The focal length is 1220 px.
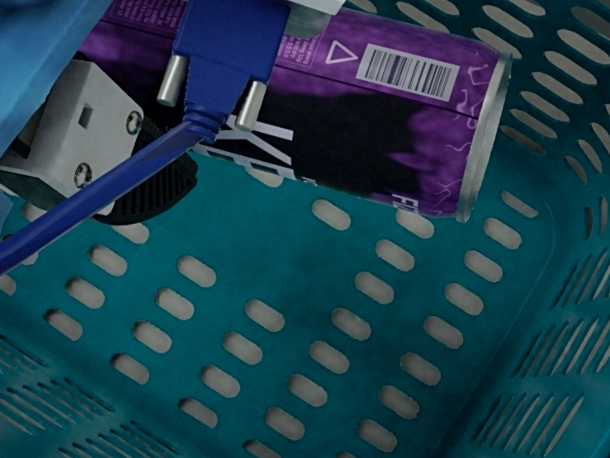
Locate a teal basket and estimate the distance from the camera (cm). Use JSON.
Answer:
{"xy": [230, 222], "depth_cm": 56.9}

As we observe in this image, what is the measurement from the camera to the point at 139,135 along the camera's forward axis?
0.368m

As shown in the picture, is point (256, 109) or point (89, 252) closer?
point (256, 109)

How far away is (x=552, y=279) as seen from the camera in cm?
55.7

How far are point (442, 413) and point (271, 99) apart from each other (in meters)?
0.235

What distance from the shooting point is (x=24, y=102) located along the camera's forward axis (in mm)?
300

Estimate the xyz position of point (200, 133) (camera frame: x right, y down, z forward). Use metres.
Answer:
(-0.023, -0.021, 0.266)

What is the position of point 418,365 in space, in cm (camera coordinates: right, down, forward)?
(5.2, 6.2, 55.8)

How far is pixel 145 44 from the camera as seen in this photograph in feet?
1.214

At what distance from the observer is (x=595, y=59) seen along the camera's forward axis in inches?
23.10

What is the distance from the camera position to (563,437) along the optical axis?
40.2 cm

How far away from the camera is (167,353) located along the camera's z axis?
556 millimetres

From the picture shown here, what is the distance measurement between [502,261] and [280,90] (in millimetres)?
232

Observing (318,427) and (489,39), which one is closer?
(318,427)

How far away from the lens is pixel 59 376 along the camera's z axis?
513mm

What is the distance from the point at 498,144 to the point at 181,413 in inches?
7.45

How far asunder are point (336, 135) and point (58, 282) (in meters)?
0.241

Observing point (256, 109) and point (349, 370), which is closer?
point (256, 109)
